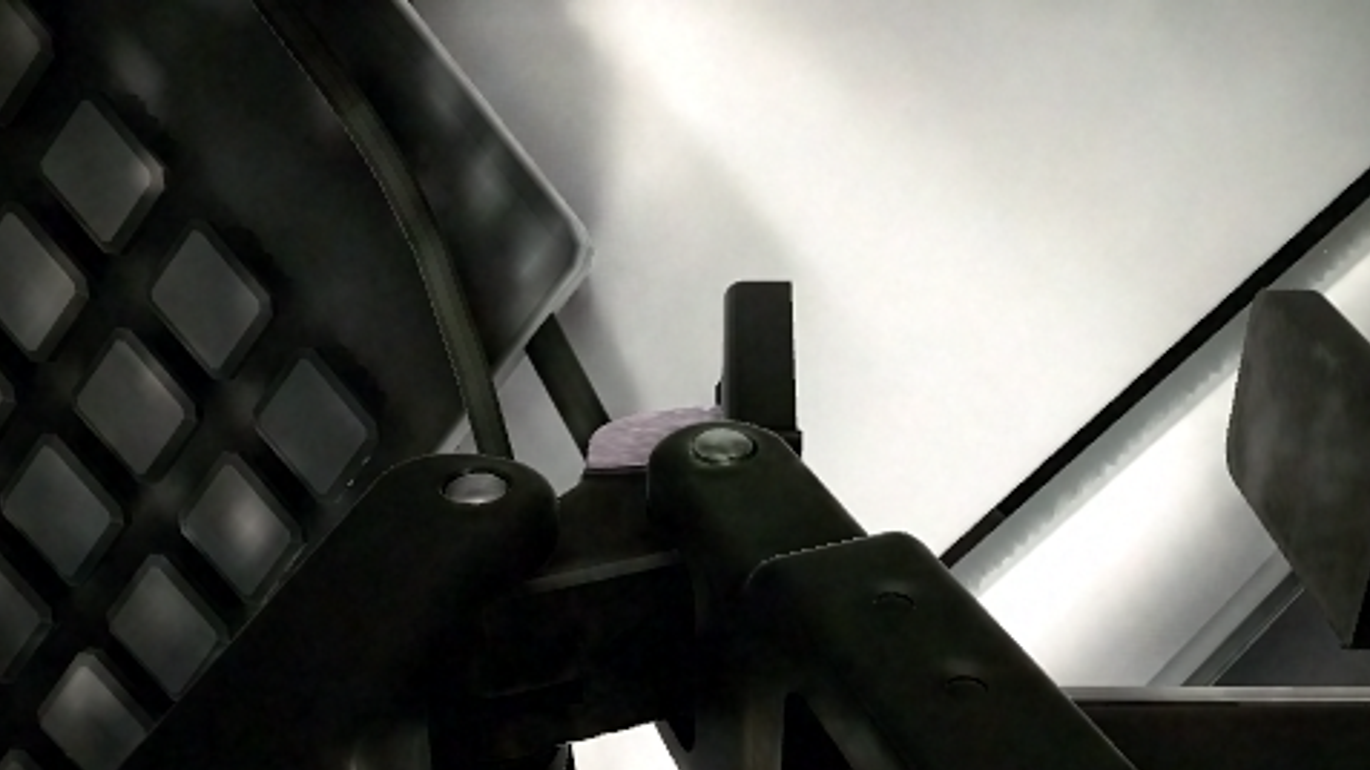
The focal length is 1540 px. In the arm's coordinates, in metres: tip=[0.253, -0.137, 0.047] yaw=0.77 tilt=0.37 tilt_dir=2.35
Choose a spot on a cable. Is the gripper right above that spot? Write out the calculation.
Cable: pixel (394, 168)
Going straight down, the gripper lands at: (926, 340)
Error right in the image ~ -0.072 m
Error up in the image ~ 0.023 m
Image right, in the arm's axes = (cos(yaw), sin(yaw)) = (cos(0.77), sin(0.77)) = (0.718, 0.696)
Image up, in the arm's axes = (-sin(yaw), cos(yaw)) = (-0.696, 0.718)
Move = error right * image right + error up * image up = -0.072 * (0.718, 0.696) + 0.023 * (-0.696, 0.718) = (-0.068, -0.034) m
Goal = tip + move = (0.253, -0.137) + (-0.068, -0.034) = (0.185, -0.171) m
Length of the move = sqrt((-0.068)**2 + (-0.034)**2) = 0.076 m
Lined up (within 0.02 m)? 0.076 >= 0.02, so no
